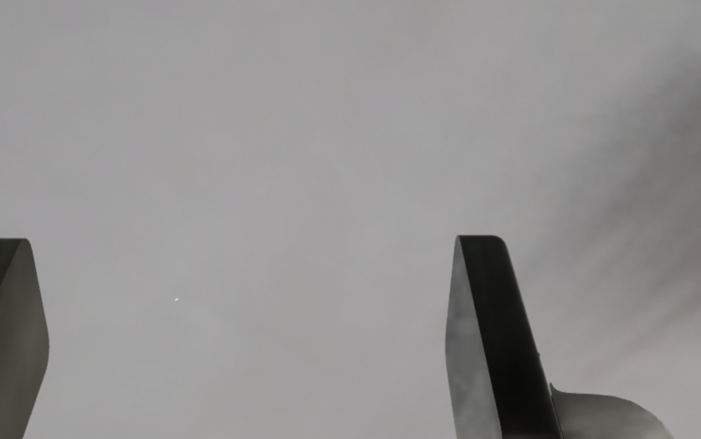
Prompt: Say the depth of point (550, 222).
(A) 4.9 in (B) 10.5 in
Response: B

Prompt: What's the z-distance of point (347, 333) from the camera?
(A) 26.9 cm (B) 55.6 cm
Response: A

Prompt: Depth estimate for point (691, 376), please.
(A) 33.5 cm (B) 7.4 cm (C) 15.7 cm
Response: A

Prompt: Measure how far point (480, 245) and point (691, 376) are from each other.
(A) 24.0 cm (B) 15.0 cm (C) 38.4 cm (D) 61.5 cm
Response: A

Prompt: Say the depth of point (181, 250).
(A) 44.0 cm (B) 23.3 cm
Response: B

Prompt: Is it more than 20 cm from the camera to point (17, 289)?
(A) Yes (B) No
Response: B

